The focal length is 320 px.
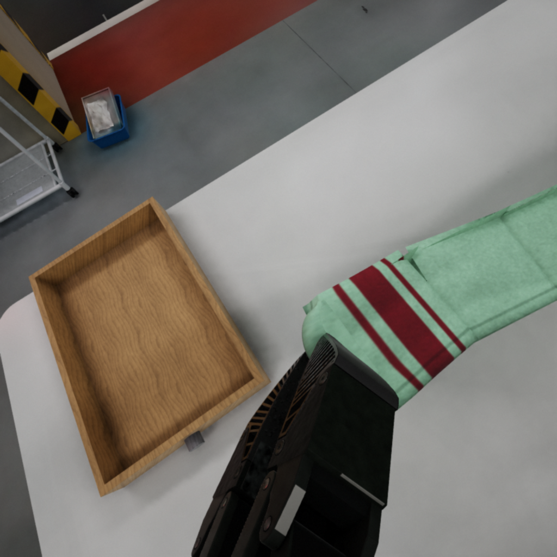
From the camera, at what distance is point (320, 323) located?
16.4 centimetres

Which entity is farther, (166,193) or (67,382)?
(166,193)

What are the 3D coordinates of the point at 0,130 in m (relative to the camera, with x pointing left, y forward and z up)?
(1.131, 1.285, 0.602)

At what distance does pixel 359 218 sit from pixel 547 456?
31.4 cm

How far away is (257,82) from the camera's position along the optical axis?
1708mm

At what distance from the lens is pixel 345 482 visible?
8.5 cm

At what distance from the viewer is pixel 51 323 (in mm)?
402

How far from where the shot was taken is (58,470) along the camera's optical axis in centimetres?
37.2

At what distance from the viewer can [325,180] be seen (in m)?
0.45

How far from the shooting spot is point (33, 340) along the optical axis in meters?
0.44

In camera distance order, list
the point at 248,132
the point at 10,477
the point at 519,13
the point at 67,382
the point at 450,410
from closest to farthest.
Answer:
the point at 450,410
the point at 67,382
the point at 519,13
the point at 10,477
the point at 248,132

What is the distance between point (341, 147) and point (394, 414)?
1.434ft

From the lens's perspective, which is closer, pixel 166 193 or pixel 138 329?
pixel 138 329

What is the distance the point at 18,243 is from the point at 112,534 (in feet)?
5.70

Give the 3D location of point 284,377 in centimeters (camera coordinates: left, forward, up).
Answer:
(-0.3, 16.3, -5.1)

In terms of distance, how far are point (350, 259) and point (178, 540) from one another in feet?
1.19

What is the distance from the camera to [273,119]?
159.0 centimetres
